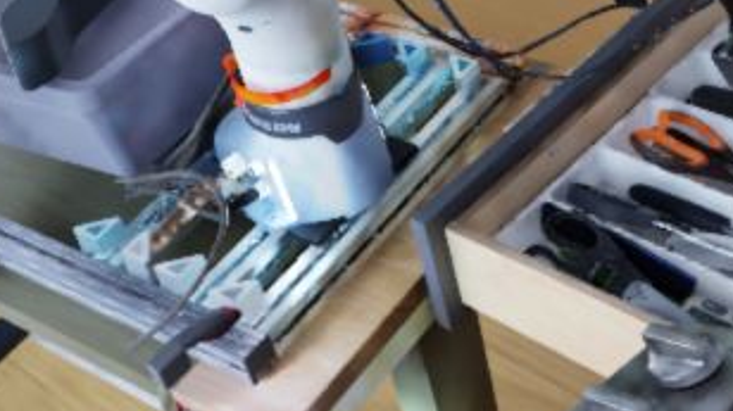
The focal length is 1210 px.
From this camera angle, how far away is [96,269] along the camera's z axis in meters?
1.29

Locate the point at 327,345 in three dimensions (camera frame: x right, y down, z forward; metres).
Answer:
(-0.039, 0.139, 1.195)

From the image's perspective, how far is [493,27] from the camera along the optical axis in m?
2.86

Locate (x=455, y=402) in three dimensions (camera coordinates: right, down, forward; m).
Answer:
(0.109, 0.241, 1.476)

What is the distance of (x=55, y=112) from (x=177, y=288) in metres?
0.23

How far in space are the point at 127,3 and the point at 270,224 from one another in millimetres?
318

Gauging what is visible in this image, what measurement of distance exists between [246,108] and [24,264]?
32.5 centimetres

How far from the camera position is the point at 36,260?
1.33m

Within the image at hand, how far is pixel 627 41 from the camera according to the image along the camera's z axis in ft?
4.19

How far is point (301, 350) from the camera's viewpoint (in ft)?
3.93

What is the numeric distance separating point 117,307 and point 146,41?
27.7 cm

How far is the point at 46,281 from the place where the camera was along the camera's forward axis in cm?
133.6

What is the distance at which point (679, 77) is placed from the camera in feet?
4.36

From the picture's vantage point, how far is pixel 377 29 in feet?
4.88
